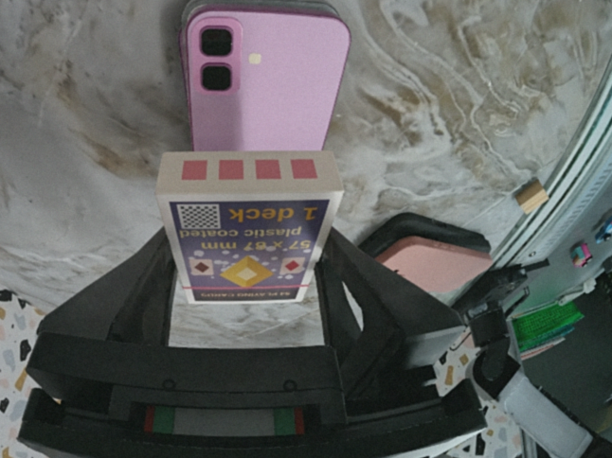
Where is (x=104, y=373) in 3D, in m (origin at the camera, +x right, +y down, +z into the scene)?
(-0.039, 0.032, 0.058)

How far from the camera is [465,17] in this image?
0.476 feet

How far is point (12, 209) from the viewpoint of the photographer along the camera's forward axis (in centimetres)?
22.8

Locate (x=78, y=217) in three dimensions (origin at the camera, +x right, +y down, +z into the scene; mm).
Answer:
(-194, -4, 246)

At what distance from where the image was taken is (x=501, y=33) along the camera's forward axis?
0.505 feet

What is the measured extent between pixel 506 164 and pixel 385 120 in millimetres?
136

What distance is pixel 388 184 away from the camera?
0.26 metres

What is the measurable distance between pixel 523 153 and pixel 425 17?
0.550 ft

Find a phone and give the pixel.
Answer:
(269,56)

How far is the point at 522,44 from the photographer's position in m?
0.16

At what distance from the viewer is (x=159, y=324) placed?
11.8 cm

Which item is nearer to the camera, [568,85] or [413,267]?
[568,85]

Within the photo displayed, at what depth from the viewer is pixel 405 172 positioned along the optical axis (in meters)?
0.25

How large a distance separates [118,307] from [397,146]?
0.20 metres

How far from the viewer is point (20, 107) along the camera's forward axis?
0.479 ft

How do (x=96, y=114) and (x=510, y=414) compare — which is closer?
(x=96, y=114)

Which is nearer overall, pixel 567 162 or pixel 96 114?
pixel 96 114

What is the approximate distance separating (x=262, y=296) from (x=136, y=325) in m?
0.09
